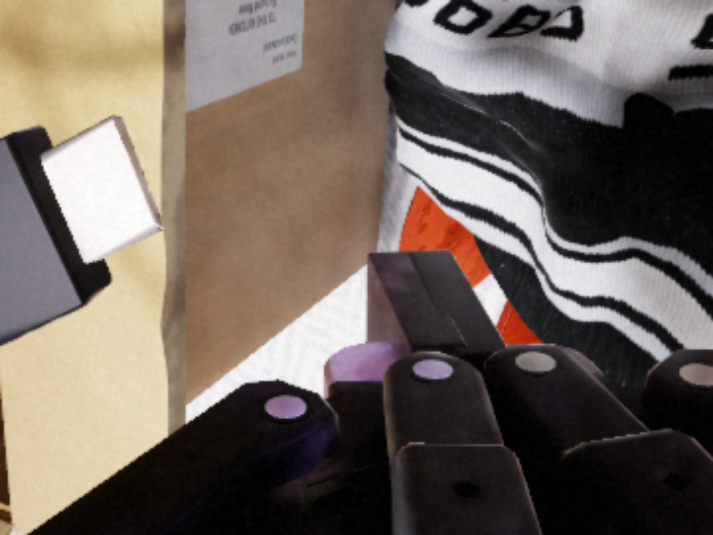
When you look at this photo, can you tell me which of the two, the spot at pixel <524, 328> or the spot at pixel <89, 466>, is positioned farther away from the camera that took it?

the spot at pixel <524, 328>

What's the camera depth reading for the spot at pixel <417, 24> (inches)?

~14.4 inches

Can you tell if the spot at pixel <518, 522> is closer to the camera than the spot at pixel <601, 16>?

yes

How far would I have to move to get from the spot at pixel <89, 466> to the spot at pixel <417, 24> in a straight line (inches)?

~7.9 inches

Does the spot at pixel <153, 214> or the spot at pixel <180, 277> sit farther from the camera?

the spot at pixel <180, 277>

